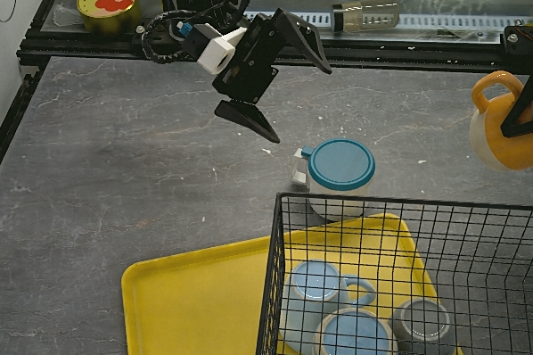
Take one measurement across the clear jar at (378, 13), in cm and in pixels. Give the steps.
Real span ≈ 5.9 cm
Edge pixels: (362, 15), (399, 11)
Span in the image = sqrt((399 - 362)^2 + (15 - 11)^2) = 37 px
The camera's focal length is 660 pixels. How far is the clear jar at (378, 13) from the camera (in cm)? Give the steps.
Depth = focal length * real span / span in the image = 660 * 5.9 / 37 = 105.2 cm
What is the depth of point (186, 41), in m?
0.689
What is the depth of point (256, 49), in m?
0.741
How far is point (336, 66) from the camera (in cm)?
108.7
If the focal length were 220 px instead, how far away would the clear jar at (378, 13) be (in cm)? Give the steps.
Depth = focal length * real span / span in the image = 220 * 5.9 / 37 = 35.1 cm
